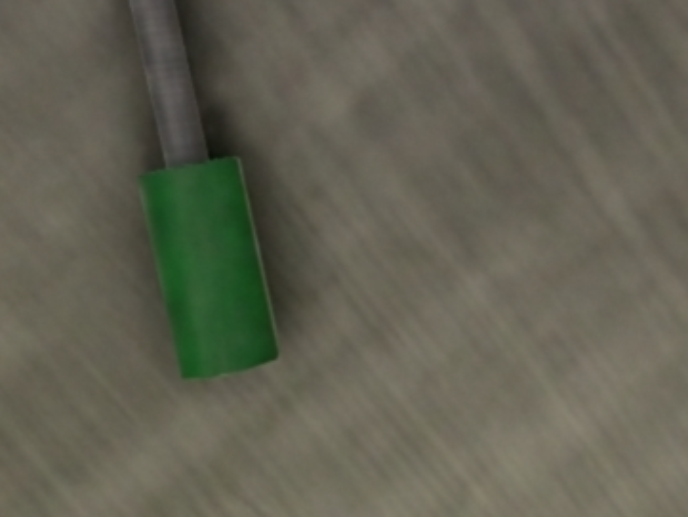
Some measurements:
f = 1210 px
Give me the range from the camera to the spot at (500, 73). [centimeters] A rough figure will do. 18 cm
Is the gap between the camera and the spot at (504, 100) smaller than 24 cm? Yes
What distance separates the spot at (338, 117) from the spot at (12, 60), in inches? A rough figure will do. 2 in
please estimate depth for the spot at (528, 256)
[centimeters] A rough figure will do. 19 cm
